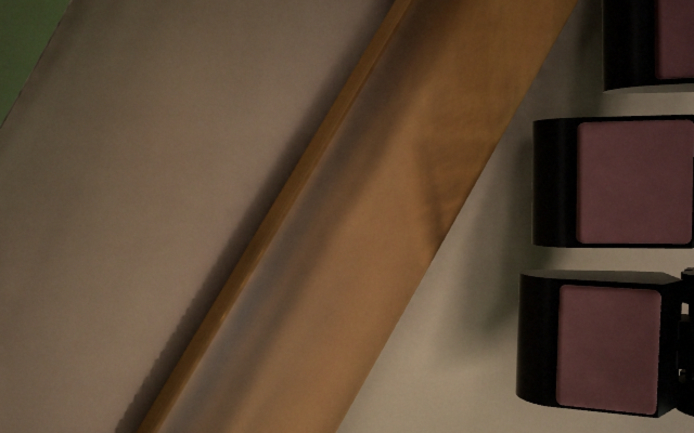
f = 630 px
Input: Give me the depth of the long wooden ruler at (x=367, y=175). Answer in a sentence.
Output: The depth is 0.108 meters.
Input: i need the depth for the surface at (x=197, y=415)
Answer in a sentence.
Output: The surface at (x=197, y=415) sits about 0.100 meters away.
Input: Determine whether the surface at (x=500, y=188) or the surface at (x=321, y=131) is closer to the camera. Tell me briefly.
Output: The surface at (x=321, y=131), I think.
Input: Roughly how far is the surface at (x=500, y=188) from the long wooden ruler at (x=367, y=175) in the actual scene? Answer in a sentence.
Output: It's about 0.043 meters.
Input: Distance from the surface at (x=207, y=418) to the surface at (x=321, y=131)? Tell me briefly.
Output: 0.050 meters
